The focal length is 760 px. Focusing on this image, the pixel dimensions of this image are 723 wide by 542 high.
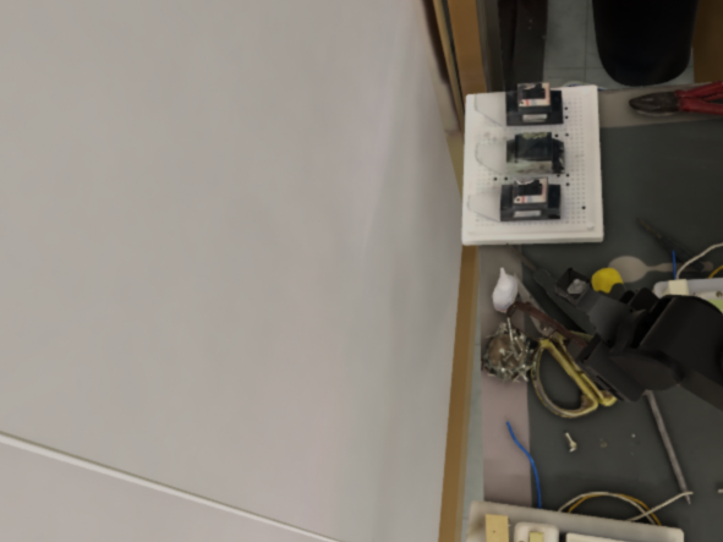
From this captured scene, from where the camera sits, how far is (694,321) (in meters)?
0.65

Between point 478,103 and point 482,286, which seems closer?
point 482,286

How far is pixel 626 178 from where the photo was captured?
99.9 centimetres

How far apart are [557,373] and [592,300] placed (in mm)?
189

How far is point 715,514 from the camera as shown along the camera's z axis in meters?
0.81

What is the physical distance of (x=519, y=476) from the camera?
0.87 meters

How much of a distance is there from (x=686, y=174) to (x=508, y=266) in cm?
26.4

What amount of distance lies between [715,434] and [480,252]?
0.36 m

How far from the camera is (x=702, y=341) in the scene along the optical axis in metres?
0.64

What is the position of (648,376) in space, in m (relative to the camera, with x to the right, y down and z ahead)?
(0.267, 0.097, 0.690)

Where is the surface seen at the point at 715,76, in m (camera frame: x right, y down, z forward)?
(0.784, -0.430, 1.664)

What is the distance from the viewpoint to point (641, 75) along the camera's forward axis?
5.936 feet

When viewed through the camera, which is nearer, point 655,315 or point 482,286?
point 655,315

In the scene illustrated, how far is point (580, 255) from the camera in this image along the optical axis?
969 millimetres

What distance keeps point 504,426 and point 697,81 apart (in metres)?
1.27

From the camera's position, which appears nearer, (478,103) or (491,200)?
(491,200)

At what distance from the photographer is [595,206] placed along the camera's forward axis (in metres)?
0.98
